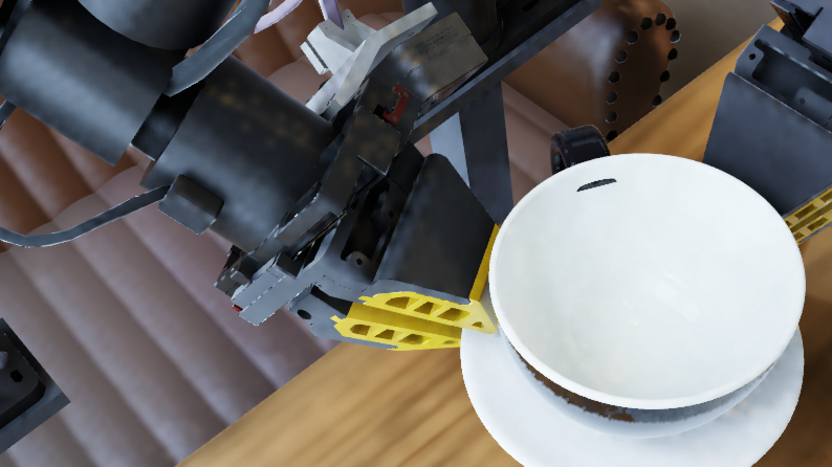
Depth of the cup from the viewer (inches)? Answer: 16.1 inches
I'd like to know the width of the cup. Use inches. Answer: 4.1 inches
